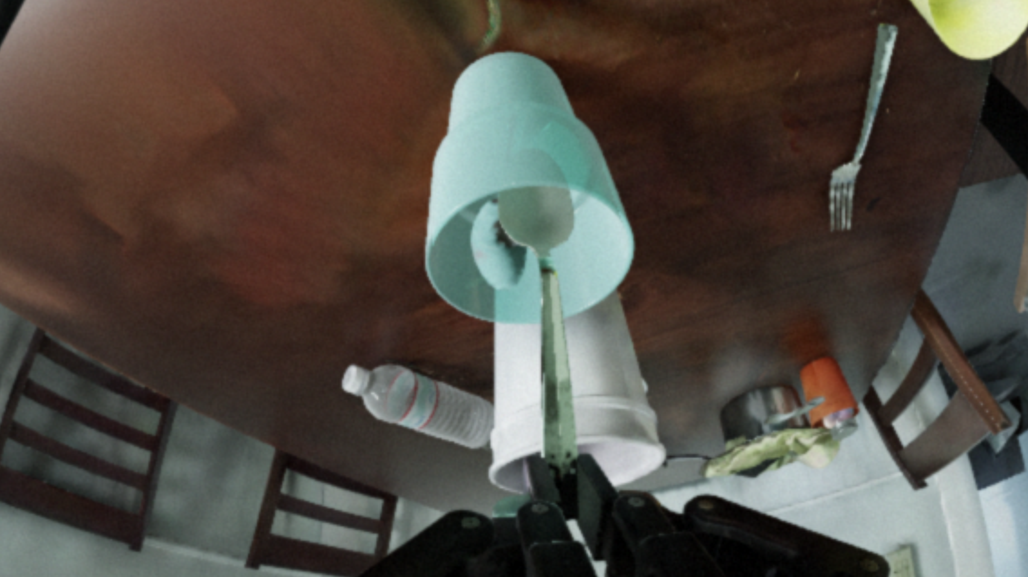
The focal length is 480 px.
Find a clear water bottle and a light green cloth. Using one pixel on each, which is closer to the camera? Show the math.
Clear water bottle: pixel (424, 404), depth ≈ 52.0 cm
Light green cloth: pixel (820, 453), depth ≈ 59.1 cm
Depths: 52.0 < 59.1
Closer to the camera: clear water bottle
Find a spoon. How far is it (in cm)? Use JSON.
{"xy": [520, 208], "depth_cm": 20.8}
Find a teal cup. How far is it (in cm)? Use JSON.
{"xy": [494, 111], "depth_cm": 18.6}
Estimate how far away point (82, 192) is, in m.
0.281
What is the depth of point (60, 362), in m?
0.765
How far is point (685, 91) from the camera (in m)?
0.253
